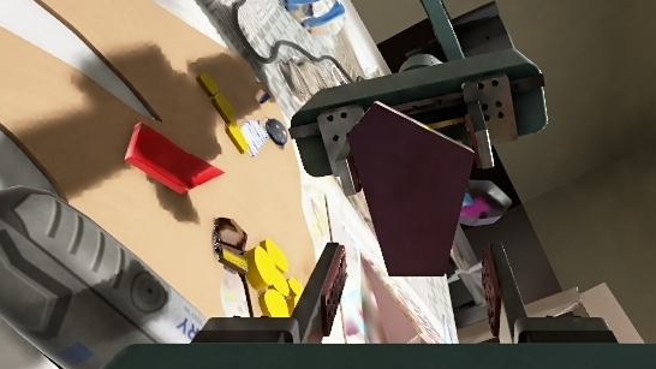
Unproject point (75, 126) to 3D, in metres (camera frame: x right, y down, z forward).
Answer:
(-0.125, -0.030, 0.294)

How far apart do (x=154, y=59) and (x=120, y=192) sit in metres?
0.13

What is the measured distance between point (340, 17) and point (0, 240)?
0.69m

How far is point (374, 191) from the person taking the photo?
0.763ft

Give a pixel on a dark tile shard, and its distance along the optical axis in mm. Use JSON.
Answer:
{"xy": [403, 189], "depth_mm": 229}

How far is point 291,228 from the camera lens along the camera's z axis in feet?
1.49

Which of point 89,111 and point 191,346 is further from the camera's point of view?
point 89,111

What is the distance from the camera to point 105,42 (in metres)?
0.35

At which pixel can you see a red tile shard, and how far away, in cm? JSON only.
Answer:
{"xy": [160, 152], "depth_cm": 33.6}

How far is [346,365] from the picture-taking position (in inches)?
4.89

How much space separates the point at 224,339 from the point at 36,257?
0.294ft

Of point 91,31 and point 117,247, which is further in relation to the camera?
point 91,31

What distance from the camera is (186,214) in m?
0.34

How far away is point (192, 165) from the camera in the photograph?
360 mm

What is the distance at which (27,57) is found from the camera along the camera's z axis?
0.945 ft

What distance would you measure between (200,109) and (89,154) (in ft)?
0.42

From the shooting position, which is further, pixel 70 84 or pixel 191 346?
pixel 70 84

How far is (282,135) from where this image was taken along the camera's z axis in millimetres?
505

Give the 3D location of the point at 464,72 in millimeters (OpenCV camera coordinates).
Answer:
(82, -67, 296)
